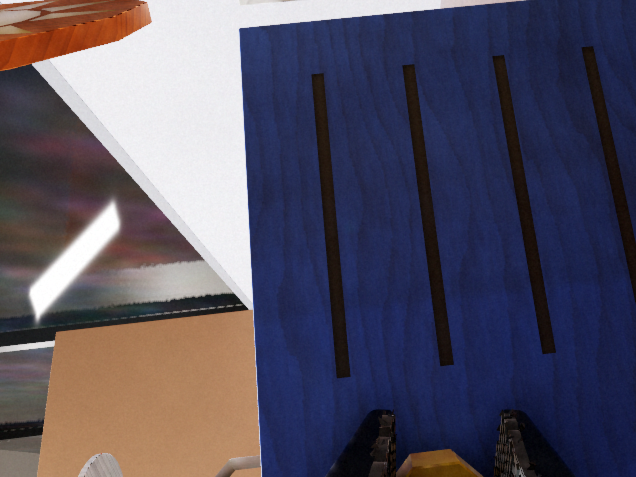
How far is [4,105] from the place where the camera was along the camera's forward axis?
30.47 inches

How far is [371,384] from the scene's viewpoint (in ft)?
0.36

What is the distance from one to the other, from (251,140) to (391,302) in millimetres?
41

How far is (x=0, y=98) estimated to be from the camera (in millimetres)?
761

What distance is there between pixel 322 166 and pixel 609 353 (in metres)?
0.06

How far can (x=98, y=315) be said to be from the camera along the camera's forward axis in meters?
1.58

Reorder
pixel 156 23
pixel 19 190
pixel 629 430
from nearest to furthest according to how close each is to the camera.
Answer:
pixel 629 430
pixel 156 23
pixel 19 190

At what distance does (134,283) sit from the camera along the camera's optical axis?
1383 mm

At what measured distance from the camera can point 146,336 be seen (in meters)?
1.41

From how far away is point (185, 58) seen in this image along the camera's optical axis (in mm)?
610

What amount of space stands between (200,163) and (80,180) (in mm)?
244

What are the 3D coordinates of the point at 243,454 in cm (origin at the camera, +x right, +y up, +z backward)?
(-13.7, -41.5, -129.1)

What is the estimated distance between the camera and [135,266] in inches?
50.80

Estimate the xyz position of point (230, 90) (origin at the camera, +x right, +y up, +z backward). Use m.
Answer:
(-0.087, 0.152, -0.660)

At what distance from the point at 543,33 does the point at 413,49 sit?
2.6 centimetres

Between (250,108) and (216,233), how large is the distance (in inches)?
35.18

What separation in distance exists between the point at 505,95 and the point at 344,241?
42 millimetres

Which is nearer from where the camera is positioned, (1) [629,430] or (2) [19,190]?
(1) [629,430]

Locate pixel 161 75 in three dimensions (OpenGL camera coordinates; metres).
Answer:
(-0.148, 0.159, -0.633)

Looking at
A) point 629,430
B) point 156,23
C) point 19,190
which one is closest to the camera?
point 629,430

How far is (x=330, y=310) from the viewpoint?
4.51 inches

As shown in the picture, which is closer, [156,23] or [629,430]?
[629,430]
